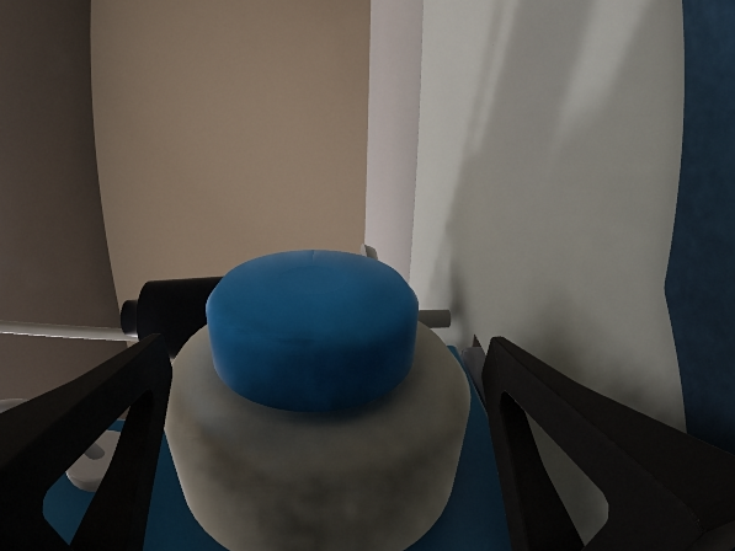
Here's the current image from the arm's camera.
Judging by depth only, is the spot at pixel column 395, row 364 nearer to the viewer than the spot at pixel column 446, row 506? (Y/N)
Y
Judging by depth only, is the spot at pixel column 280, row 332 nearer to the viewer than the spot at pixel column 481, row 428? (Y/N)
Y
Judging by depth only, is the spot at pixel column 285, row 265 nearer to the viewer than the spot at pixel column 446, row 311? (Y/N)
Y
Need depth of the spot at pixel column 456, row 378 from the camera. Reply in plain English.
13.5 centimeters from the camera.
